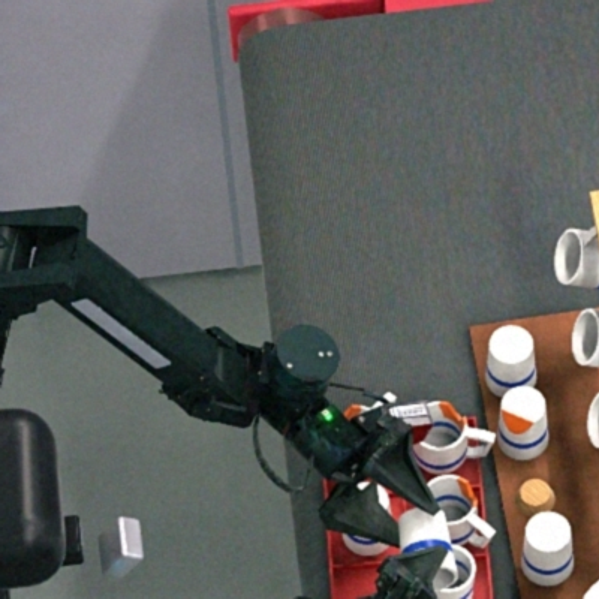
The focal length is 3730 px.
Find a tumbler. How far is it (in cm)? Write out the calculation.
Pixel: (523, 421)
Endpoints: (499, 423), (546, 423)
Apparent size = 546 - 499 = 47 px
True size ~ 4.8 cm
Distance from the camera = focal length * true size / apparent size = 3730 * 4.8 / 47 = 380.9 cm
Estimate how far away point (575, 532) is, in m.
3.72
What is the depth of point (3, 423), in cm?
327.5
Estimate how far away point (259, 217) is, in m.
3.97
